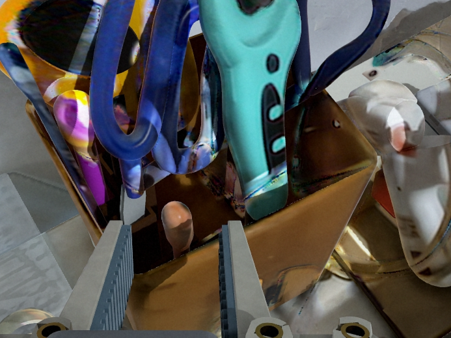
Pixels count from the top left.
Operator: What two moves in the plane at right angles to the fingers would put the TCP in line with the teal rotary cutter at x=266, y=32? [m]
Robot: right by 0.037, then up by 0.060
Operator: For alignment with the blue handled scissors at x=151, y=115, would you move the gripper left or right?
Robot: left
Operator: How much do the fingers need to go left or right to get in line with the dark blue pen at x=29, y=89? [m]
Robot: left by 0.062
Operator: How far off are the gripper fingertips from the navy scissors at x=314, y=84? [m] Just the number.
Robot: 0.121
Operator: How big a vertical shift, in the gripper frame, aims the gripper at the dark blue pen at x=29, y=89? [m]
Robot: up by 0.040
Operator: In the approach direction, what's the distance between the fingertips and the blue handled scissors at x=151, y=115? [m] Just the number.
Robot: 0.072
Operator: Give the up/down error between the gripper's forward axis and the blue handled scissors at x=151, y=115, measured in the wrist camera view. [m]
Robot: up by 0.026
